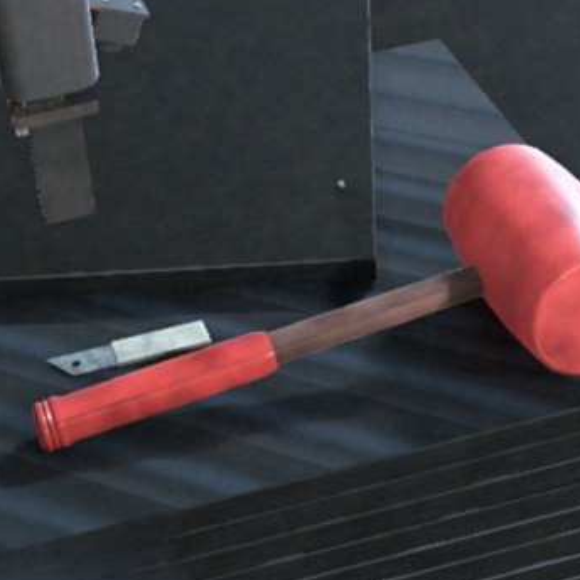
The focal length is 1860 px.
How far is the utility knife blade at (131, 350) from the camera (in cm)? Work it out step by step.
True size ≈ 7.7 cm
Opposite edges: (61, 368), (205, 332)
Size in pixels = √((205 − 61)² + (368 − 332)²) = 148 px
Distance = focal length × true size ÷ size in pixels = 1860 × 7.7 ÷ 148 = 96.8 cm
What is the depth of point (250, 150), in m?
1.109
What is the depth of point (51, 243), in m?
1.038
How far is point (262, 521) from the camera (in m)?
0.874
